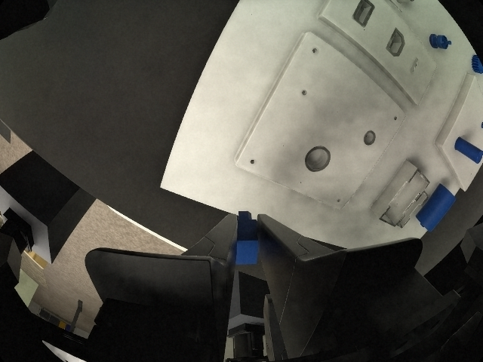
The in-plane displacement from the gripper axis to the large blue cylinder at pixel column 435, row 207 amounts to 9.7 inches right and 1.2 inches down.
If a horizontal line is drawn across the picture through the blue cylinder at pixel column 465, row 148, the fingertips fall below it.
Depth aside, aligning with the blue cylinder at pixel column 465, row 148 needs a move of 9.5 inches right and 2.0 inches up.
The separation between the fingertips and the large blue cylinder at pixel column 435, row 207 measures 9.9 inches.
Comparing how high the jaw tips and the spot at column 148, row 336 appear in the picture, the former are higher.
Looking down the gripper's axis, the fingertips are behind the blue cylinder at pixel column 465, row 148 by 0.7 inches.
